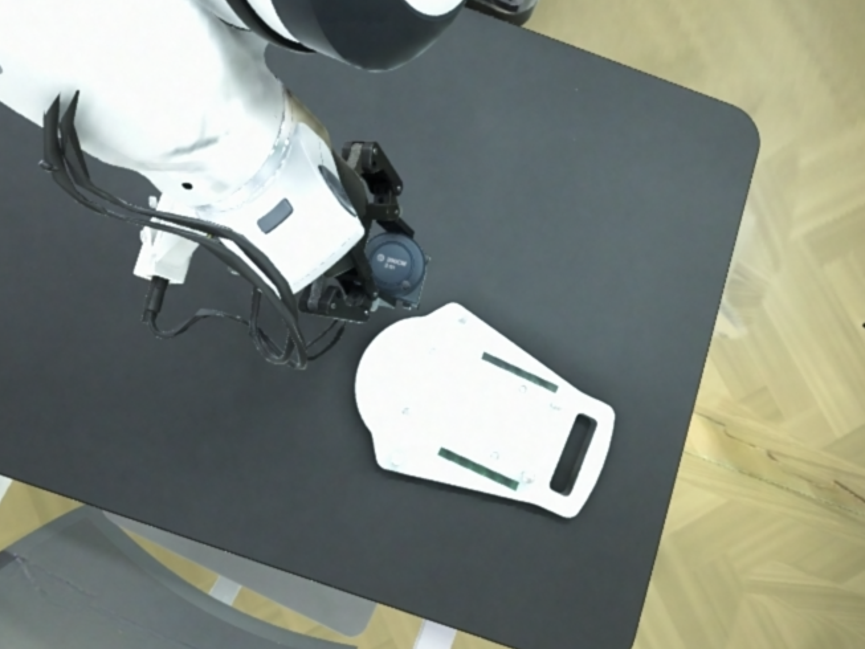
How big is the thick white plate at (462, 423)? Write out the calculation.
Physical span ~ 28.1 cm
Opposite edges: (357, 369), (610, 437)
Span in pixels = sqrt((610 - 357)**2 + (437 - 369)**2) = 262 px
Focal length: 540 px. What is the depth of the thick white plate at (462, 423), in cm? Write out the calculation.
Distance = focal length * physical span / span in pixels = 540 * 28.1 / 262 = 57.9 cm
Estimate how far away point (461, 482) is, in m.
0.562
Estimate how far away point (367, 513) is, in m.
0.572
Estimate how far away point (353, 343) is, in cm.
59.8
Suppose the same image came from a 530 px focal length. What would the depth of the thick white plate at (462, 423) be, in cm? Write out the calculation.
Distance = focal length * physical span / span in pixels = 530 * 28.1 / 262 = 56.8 cm
